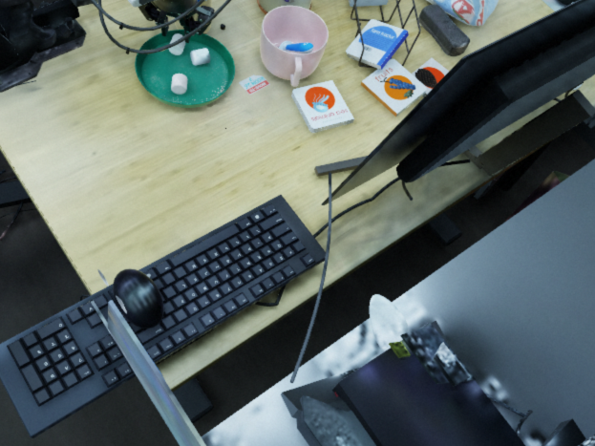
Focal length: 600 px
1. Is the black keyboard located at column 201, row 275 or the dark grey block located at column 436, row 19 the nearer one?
black keyboard
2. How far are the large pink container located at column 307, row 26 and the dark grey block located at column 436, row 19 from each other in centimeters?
30.5
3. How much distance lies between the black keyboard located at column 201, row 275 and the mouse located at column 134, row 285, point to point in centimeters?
10.1
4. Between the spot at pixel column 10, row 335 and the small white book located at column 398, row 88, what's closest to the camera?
small white book located at column 398, row 88
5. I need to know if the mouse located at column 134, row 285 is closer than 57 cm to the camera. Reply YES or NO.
NO
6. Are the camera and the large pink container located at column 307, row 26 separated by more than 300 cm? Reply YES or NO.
NO
